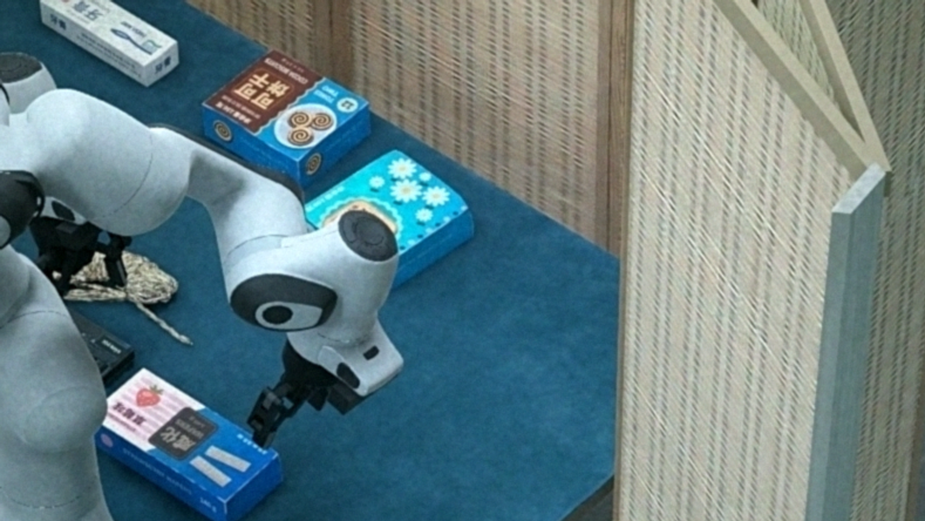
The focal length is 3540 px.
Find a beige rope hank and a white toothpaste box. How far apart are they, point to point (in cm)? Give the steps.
Beige rope hank: at (156, 290), depth ≈ 425.0 cm
White toothpaste box: at (128, 46), depth ≈ 452.5 cm
Difference across the image ≈ 32.3 cm
Depth difference = 452.5 - 425.0 = 27.5 cm
Total distance = sqrt(difference across the image^2 + depth difference^2) = sqrt(32.3^2 + 27.5^2) = 42.4 cm
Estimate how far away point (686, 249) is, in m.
3.542
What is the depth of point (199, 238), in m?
4.346
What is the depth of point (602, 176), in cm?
472.6
